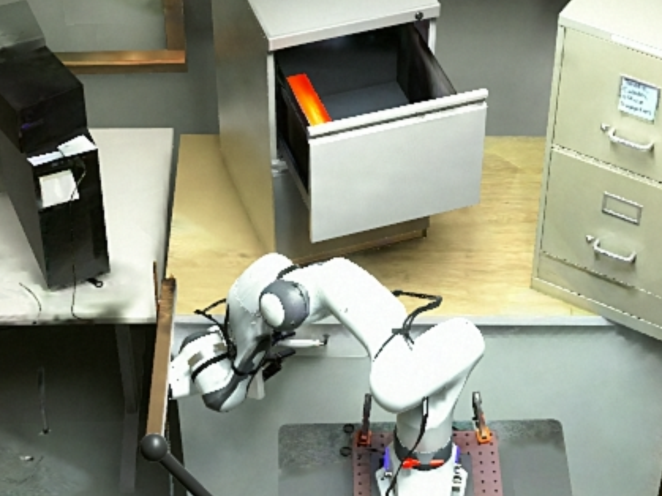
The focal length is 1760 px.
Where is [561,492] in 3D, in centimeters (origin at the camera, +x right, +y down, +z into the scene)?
(47.7, 50.4, 360.9)

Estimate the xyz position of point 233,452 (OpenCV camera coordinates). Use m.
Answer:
(-0.245, 0.511, 4.381)

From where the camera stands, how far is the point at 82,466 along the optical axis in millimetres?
4828

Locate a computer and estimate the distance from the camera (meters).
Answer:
[63, 206], 4.162 meters

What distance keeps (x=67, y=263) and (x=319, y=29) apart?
1.01 m

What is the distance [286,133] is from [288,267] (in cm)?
36.2

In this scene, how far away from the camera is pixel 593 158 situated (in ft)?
12.22

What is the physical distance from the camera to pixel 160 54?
15.309ft

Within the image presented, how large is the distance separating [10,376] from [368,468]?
175.3 cm

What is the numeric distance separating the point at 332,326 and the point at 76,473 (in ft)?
3.66

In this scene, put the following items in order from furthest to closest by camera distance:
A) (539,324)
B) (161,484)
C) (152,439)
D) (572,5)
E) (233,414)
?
(161,484) > (233,414) > (539,324) > (572,5) > (152,439)

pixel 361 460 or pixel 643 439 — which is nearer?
pixel 361 460

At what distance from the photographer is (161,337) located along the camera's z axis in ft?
10.12

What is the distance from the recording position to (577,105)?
12.000ft

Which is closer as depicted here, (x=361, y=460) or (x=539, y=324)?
(x=361, y=460)

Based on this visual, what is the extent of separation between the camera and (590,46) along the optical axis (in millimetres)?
3548

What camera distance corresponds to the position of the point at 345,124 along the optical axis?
11.443 ft

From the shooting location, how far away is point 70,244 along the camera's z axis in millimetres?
4249
